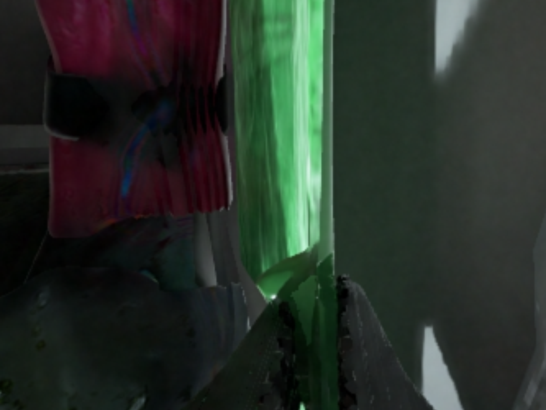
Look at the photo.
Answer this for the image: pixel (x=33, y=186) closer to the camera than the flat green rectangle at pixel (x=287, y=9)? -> no
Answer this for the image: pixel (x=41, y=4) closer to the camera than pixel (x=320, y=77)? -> no
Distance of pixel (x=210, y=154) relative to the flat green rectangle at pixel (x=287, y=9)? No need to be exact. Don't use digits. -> twenty-four centimetres
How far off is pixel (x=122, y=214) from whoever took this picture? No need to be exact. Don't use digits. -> thirty-eight centimetres
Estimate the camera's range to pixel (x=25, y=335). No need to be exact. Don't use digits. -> thirty-six centimetres
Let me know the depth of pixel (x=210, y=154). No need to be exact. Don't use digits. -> thirty-eight centimetres
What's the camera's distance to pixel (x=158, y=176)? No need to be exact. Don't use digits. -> thirty-seven centimetres
